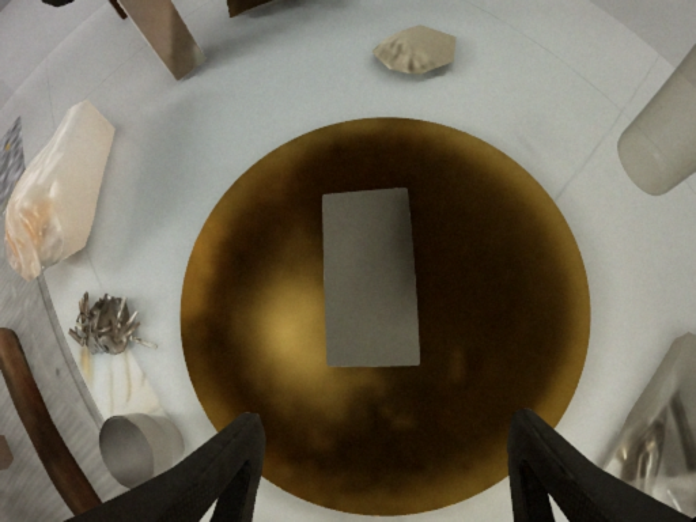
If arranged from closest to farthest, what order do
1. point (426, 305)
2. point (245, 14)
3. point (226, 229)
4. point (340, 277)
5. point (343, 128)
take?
point (340, 277) < point (426, 305) < point (226, 229) < point (343, 128) < point (245, 14)

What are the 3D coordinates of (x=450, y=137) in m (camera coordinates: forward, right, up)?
(0.270, 0.089, 0.106)

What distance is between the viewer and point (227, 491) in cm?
7.7

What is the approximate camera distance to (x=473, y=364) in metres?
0.204

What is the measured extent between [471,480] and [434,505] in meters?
0.033

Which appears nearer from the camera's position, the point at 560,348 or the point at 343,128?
the point at 560,348

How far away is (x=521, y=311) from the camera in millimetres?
213

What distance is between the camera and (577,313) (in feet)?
0.725

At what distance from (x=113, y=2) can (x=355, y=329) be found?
761 mm

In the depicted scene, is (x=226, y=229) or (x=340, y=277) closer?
(x=340, y=277)

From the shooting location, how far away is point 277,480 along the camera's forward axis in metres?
0.207

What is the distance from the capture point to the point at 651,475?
158 millimetres

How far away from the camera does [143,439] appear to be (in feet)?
0.810

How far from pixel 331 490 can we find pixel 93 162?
0.429 metres

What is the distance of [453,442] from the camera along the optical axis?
0.194 m

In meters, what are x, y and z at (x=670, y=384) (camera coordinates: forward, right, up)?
(0.187, 0.287, -0.110)

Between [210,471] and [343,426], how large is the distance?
0.154 m
